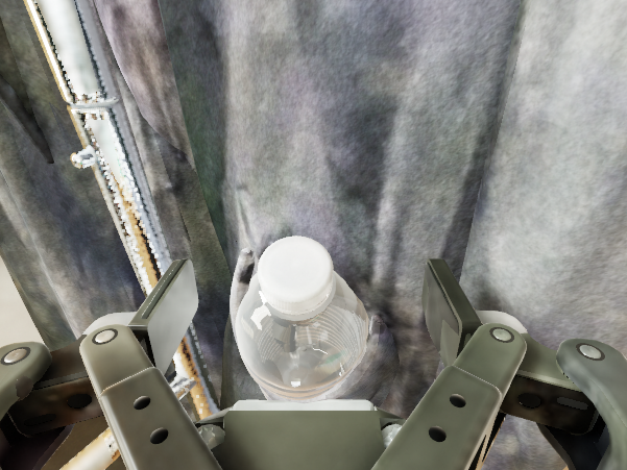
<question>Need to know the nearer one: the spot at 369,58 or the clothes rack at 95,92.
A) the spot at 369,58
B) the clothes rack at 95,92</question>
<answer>A) the spot at 369,58</answer>
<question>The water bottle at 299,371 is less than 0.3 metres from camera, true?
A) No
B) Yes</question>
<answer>B) Yes</answer>
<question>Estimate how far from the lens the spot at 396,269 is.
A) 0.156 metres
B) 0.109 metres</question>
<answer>A) 0.156 metres</answer>
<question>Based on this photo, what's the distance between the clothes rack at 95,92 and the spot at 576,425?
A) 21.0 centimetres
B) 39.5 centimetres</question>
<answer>A) 21.0 centimetres</answer>
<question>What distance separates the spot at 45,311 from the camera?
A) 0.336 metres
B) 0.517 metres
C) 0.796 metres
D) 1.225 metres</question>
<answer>B) 0.517 metres</answer>
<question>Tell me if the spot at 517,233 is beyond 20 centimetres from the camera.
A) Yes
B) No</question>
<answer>B) No</answer>
